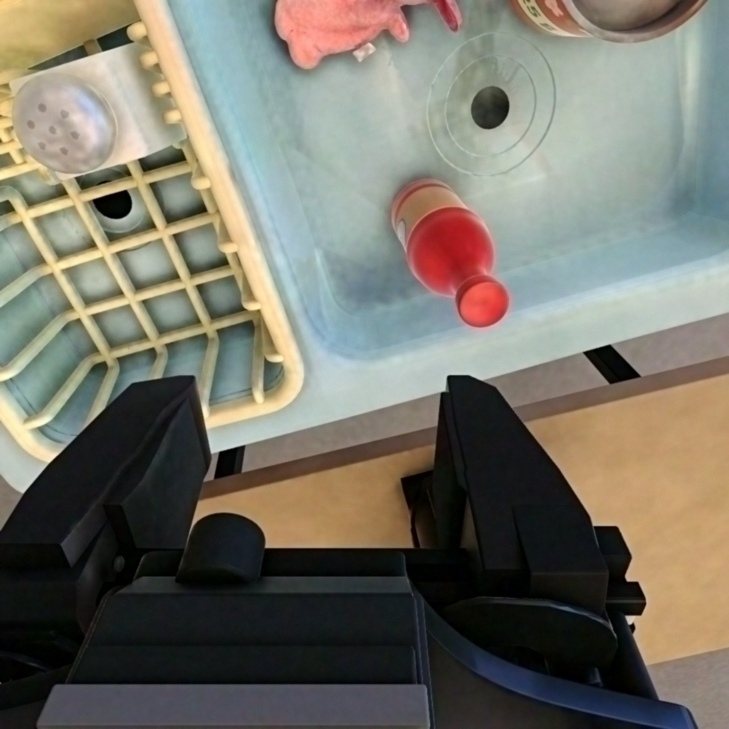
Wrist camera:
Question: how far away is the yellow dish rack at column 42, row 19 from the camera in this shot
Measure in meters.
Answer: Approx. 0.182 meters

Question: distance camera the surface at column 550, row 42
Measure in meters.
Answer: Approx. 0.241 meters

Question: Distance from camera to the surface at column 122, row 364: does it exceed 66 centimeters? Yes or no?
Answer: No

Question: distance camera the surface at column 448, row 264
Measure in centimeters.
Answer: Approx. 20.0 centimeters

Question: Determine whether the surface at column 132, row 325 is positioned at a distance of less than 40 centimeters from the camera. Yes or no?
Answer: Yes

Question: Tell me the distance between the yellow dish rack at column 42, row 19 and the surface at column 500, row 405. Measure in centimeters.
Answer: Approx. 19.3 centimeters

